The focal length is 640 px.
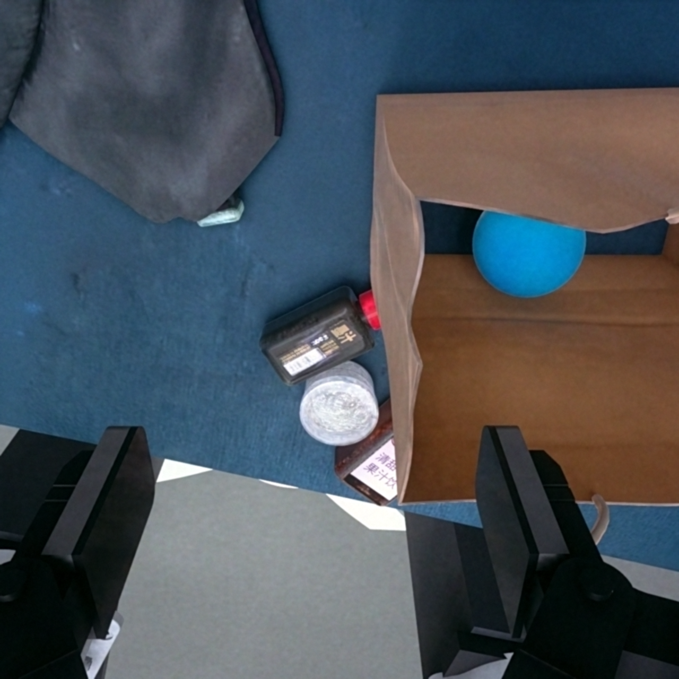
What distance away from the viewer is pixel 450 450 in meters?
0.248

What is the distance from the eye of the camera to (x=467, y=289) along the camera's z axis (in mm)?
400

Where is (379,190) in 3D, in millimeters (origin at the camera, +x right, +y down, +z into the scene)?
(18, -69, 297)

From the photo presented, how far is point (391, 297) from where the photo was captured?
0.957 feet

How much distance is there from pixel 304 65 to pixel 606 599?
357 millimetres

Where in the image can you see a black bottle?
(306, 331)

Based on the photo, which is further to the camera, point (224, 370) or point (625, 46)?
point (224, 370)

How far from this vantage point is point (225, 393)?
499 millimetres

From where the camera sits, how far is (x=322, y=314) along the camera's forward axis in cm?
43.0

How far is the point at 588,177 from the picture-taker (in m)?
0.210

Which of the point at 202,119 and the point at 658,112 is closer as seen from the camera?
the point at 658,112

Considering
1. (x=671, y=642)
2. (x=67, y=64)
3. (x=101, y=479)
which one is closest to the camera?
(x=671, y=642)

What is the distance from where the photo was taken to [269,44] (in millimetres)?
373

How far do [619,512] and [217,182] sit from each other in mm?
437

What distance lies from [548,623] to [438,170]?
0.506 ft

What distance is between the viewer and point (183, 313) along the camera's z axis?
0.465 metres

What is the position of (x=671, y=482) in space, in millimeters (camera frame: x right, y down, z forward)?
(121, 52, 232)

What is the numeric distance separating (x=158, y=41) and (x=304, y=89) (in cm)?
8.8
